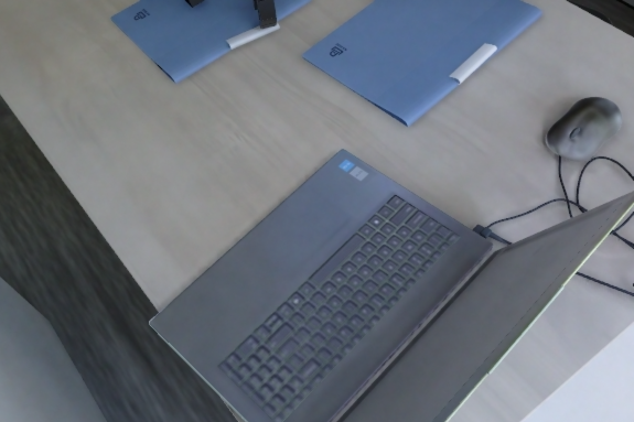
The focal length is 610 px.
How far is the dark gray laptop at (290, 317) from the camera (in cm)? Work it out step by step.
Physical size ≈ 35.9 cm
Edge pixels: (219, 394), (410, 190)
Size in the image = √((410 − 219)² + (394 − 190)²) = 279 px
Distance from the camera = focal length × physical size ÷ size in the image = 610 × 35.9 ÷ 279 = 78.5 cm
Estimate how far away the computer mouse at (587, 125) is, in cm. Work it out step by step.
Physical size ≈ 10.8 cm
Edge pixels: (558, 155), (612, 101)
Size in the image = √((612 − 558)² + (155 − 101)²) = 76 px
Distance from the camera = focal length × physical size ÷ size in the image = 610 × 10.8 ÷ 76 = 86.7 cm
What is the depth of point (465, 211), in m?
0.798
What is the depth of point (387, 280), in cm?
74.1
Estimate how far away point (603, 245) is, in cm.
74.8
